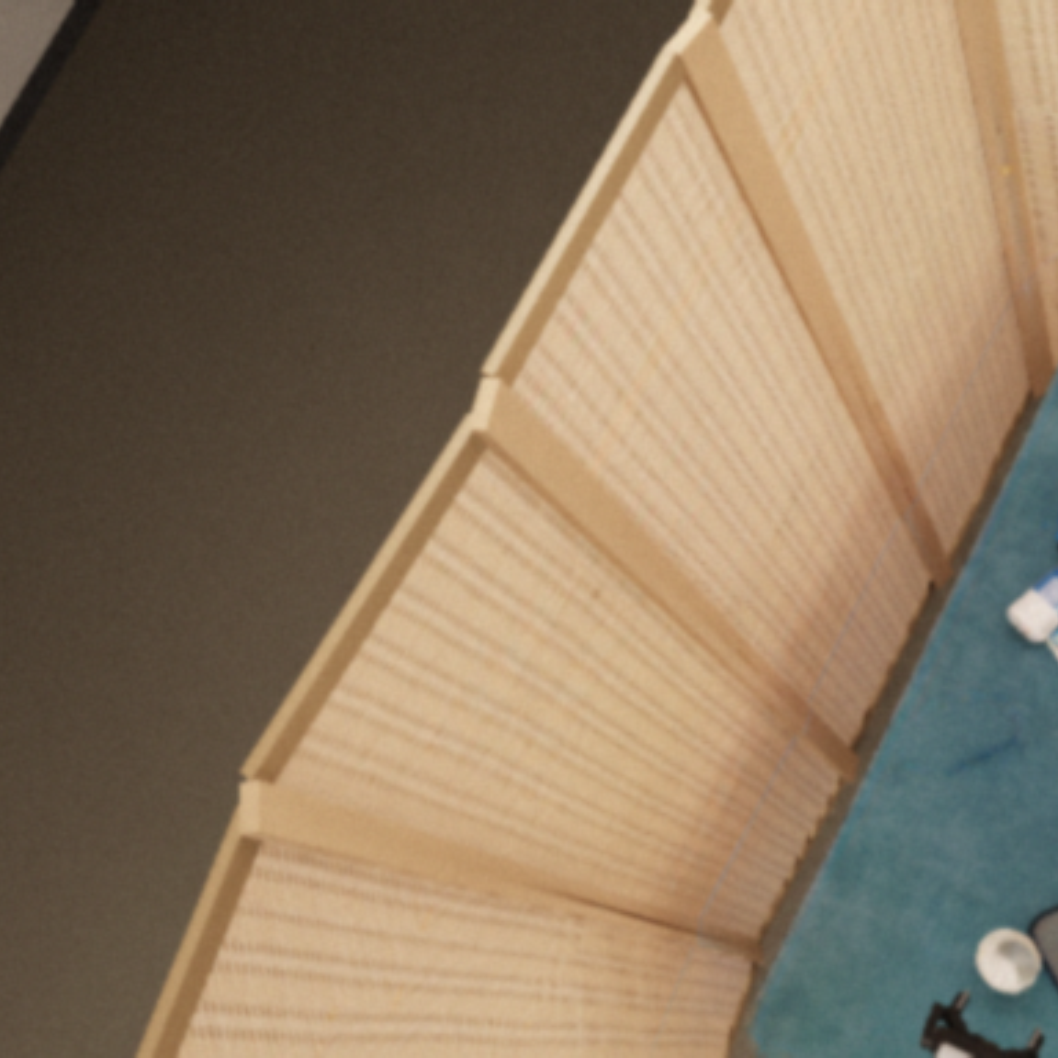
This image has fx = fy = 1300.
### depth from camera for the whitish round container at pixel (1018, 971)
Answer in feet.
5.9

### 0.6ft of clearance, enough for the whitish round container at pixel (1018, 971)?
Yes.

